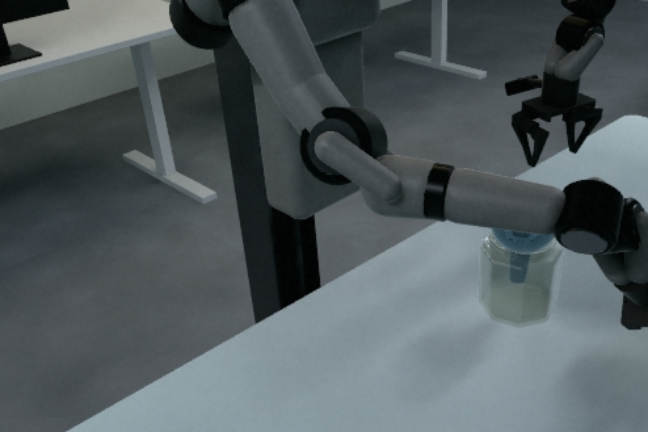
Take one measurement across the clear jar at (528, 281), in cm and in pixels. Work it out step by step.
Real size ~ 11.8 cm
Opposite edges: (479, 277), (559, 285)
Apparent size = sqrt((559 - 479)**2 + (285 - 277)**2) = 80 px
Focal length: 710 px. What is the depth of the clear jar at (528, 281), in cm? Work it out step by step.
Depth = focal length * real size / apparent size = 710 * 11.8 / 80 = 104.7 cm
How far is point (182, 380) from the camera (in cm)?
99.7
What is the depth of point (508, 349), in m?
1.02
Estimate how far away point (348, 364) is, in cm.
101.0
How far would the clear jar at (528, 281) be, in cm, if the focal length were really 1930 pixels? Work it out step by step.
Depth = focal length * real size / apparent size = 1930 * 11.8 / 80 = 284.7 cm
